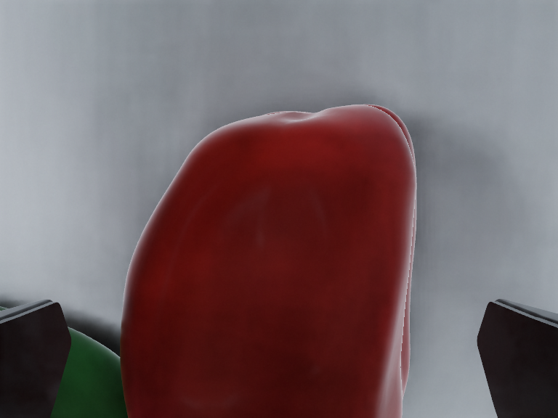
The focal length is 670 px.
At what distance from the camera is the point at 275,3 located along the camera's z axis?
0.502 feet

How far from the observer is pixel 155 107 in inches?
6.40

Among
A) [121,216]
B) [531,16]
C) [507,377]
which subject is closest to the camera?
[507,377]

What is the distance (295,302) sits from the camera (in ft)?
0.38

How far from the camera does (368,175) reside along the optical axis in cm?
11.6

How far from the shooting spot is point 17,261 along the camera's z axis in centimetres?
17.8

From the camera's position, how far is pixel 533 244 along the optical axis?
16.3cm

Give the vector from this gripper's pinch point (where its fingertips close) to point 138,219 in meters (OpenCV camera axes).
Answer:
(-0.035, -0.017, 0.051)

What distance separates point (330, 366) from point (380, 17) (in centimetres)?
8.1

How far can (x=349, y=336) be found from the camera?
11.5 centimetres

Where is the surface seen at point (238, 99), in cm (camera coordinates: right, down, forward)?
(-1.0, -2.6, 16.0)

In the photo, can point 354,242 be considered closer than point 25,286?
Yes

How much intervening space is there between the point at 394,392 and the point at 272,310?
3.3 cm

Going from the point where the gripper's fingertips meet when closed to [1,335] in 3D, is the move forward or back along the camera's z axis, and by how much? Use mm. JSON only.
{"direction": "back", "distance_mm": 27}

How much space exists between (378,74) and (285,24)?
2.4 cm

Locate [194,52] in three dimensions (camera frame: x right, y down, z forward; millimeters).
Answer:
(-20, -37, 158)

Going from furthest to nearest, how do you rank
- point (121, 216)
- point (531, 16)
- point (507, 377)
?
1. point (121, 216)
2. point (531, 16)
3. point (507, 377)

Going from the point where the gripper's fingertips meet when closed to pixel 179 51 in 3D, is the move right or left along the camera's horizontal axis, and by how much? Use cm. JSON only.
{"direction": "left", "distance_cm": 2.3}

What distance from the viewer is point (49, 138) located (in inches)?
6.59

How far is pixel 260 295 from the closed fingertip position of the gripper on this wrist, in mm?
5

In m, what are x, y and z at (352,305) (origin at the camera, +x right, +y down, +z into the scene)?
(0.013, 0.017, 0.115)

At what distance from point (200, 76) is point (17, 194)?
58 millimetres

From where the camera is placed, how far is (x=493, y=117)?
0.15 metres

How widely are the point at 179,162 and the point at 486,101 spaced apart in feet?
0.24

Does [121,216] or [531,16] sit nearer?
[531,16]

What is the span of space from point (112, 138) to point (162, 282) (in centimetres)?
5.9

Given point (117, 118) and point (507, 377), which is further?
point (117, 118)
